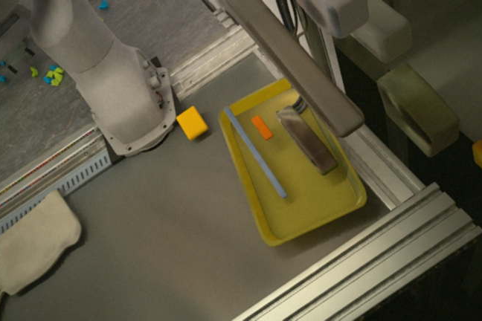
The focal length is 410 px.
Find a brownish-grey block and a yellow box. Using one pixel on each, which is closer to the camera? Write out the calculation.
Brownish-grey block: at (294, 131), depth ~ 61.0 cm
Yellow box: at (195, 127), depth ~ 73.6 cm
Compare the depths: 61.0 < 73.6
Closer: brownish-grey block
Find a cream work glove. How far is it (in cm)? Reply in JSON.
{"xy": [43, 248], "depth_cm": 72.4}
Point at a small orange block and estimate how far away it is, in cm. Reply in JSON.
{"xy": [267, 135], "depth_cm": 62.9}
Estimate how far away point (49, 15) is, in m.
0.652
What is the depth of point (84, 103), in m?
0.901
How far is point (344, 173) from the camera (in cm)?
60.4
